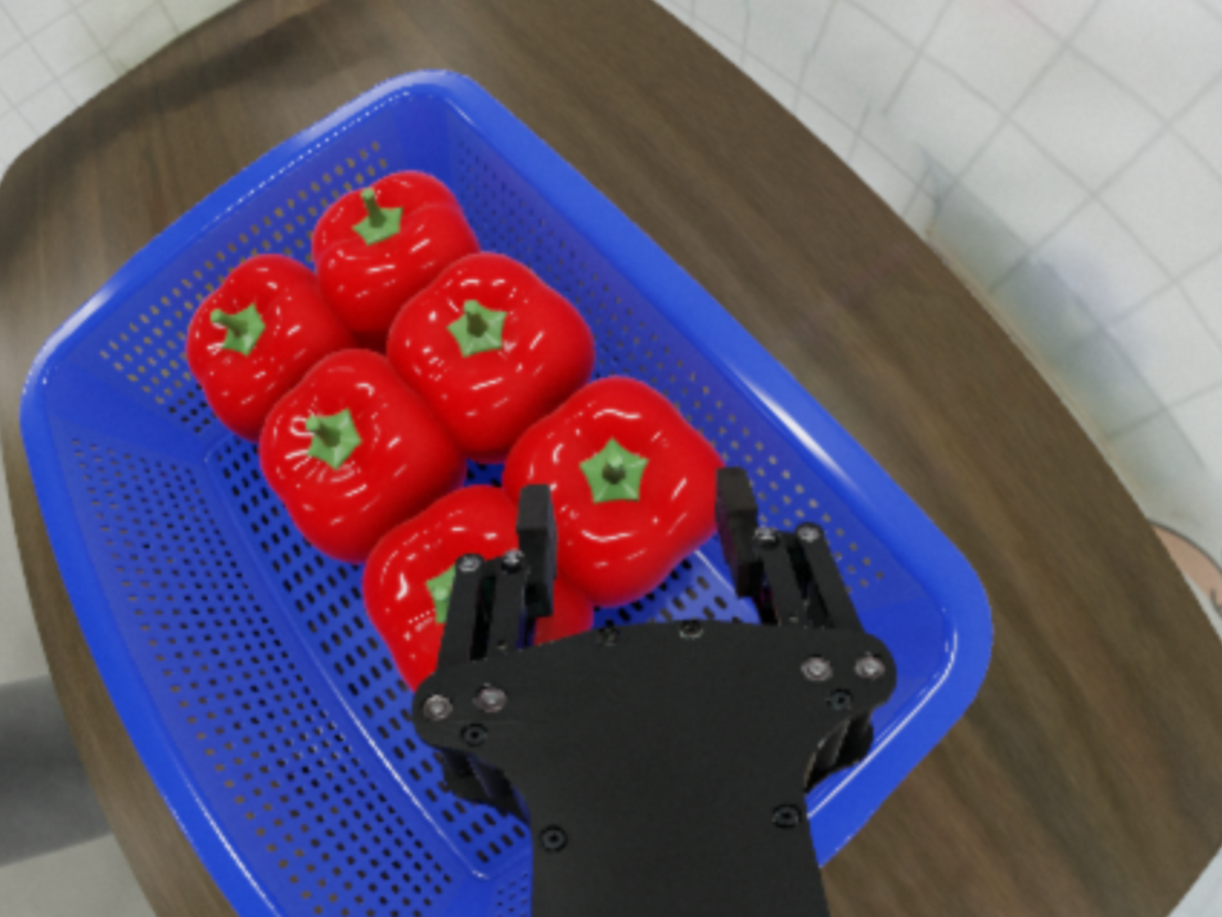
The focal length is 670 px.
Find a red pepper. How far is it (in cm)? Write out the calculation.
Position in the image: (485, 327)
Endpoints: (429, 407), (553, 291)
Span in pixels = sqrt((553 - 429)^2 + (407 - 291)^2) = 170 px
Physical span ≈ 6.4 cm
Distance from the camera = focal length * physical span / span in pixels = 670 * 6.4 / 170 = 25.2 cm
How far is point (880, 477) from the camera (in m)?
0.205
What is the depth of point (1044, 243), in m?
0.359
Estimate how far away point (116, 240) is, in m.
0.394
